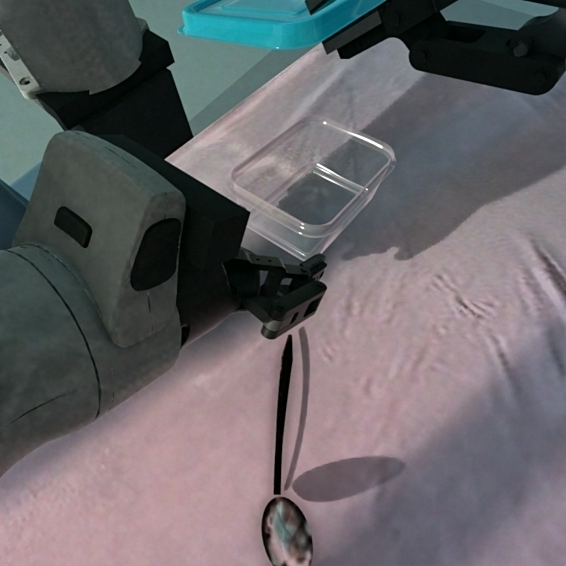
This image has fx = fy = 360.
Q1. Tell me if the spoon at (277, 530) is nearer to the camera than 40 centimeters.
A1. Yes.

Q2. Between the clear plastic container at (323, 177) and the point at (178, 346), what's the distance (centimetres)? Just the number.
A2. 26.3

Q3. What's the depth of the clear plastic container at (323, 177) in this frame (centimetres)? Just the number.
A3. 38.1

Q4. Does the point at (136, 371) fall at a range of less than 36 centimeters from the camera?
A4. Yes.

